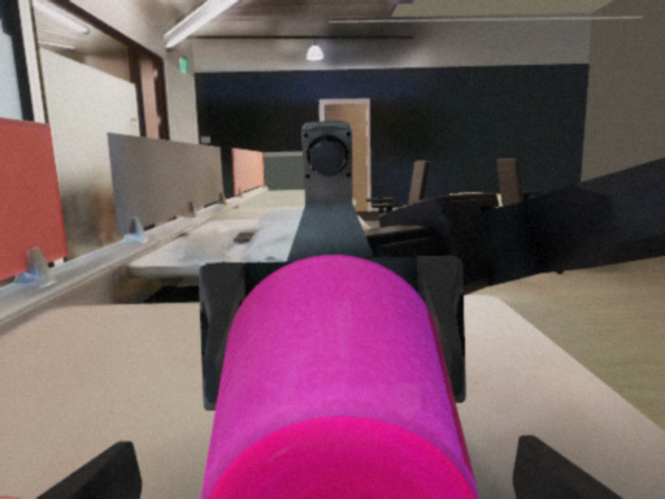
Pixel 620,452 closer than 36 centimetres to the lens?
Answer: No
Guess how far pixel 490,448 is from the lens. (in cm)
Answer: Approx. 46.0 centimetres
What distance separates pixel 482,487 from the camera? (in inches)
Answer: Approx. 16.0 inches
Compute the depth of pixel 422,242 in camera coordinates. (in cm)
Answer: Approx. 43.0 centimetres
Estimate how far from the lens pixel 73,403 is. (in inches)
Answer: Approx. 22.4 inches
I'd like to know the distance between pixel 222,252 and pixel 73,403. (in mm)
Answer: Approx. 851 millimetres
